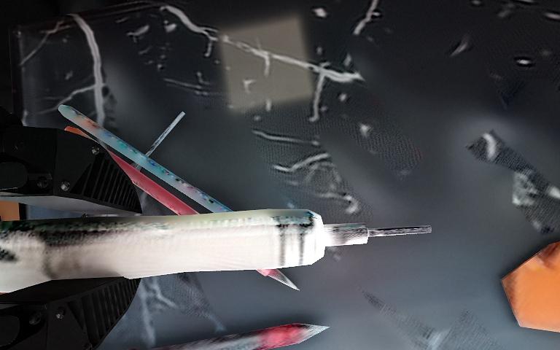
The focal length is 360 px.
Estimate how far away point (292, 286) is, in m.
0.20
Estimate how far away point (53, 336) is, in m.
0.11
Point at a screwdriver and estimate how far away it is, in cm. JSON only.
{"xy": [160, 141], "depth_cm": 21.8}
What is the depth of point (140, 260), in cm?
14.9
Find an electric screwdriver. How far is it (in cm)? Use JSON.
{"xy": [66, 257], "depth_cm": 14.5}
